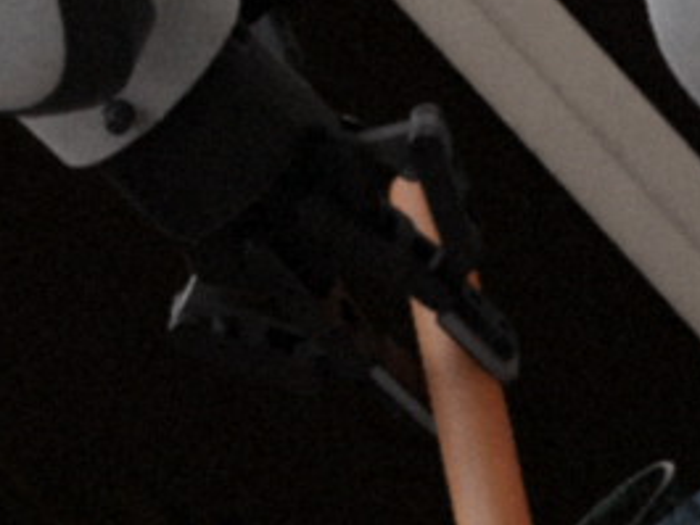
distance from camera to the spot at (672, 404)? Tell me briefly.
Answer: Roughly 408cm from the viewpoint.
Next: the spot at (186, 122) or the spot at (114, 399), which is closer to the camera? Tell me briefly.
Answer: Should be the spot at (186, 122).
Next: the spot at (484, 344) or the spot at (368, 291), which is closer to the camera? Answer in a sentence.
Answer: The spot at (484, 344) is closer.
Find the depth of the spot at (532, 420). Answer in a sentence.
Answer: It's roughly 401cm from the lens.
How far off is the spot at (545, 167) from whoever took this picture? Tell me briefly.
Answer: Maybe 410cm.
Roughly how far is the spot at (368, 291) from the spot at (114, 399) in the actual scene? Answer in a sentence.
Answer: The distance is about 21cm.
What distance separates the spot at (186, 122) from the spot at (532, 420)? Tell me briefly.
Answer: Best guess: 134cm.
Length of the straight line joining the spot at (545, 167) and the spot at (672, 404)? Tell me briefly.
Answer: About 15cm apart.
